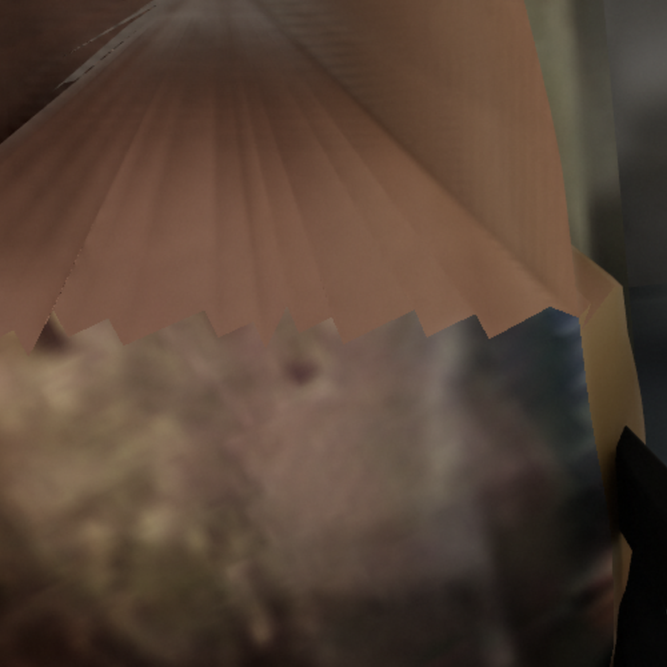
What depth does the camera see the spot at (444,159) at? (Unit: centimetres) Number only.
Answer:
10.5
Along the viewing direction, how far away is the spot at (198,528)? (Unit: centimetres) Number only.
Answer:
10.2
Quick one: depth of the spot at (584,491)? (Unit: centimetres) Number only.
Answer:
10.8
